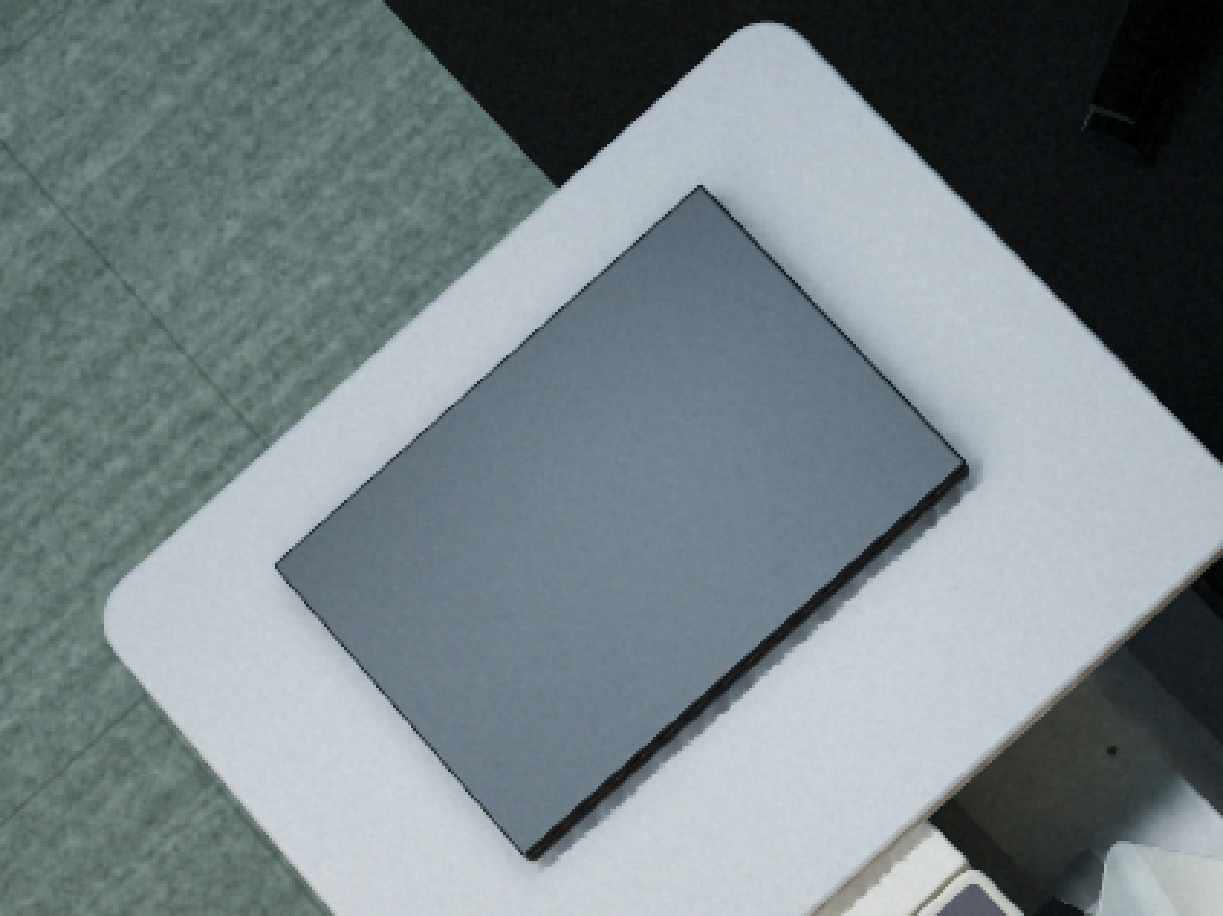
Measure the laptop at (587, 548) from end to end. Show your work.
Real size ~ 31.9 cm
Edges: (402, 715), (837, 326)
Size in pixels = sqrt((837 - 402)**2 + (715 - 326)**2) = 584 px
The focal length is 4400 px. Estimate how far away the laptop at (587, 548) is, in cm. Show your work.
Depth = focal length * real size / size in pixels = 4400 * 31.9 / 584 = 240.3 cm
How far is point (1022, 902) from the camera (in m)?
2.457
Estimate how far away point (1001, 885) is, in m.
2.462
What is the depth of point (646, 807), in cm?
237.8
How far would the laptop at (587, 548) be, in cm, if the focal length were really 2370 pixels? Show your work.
Depth = focal length * real size / size in pixels = 2370 * 31.9 / 584 = 129.5 cm
